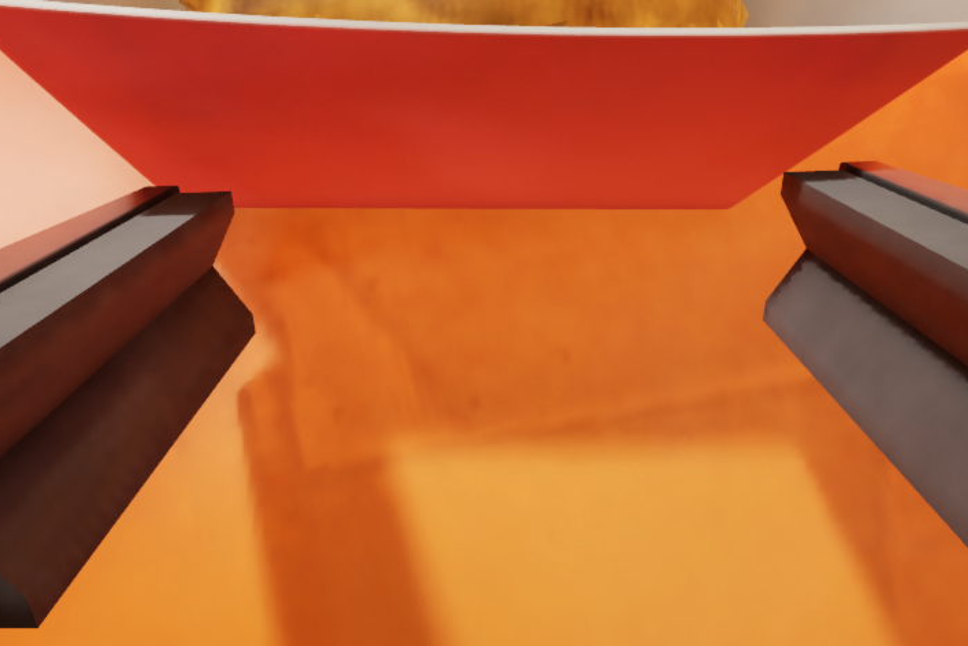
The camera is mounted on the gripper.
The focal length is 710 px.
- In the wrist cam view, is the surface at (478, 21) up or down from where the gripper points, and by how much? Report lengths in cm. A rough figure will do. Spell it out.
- Three centimetres up.
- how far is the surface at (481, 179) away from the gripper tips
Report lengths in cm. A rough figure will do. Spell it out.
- One centimetre.
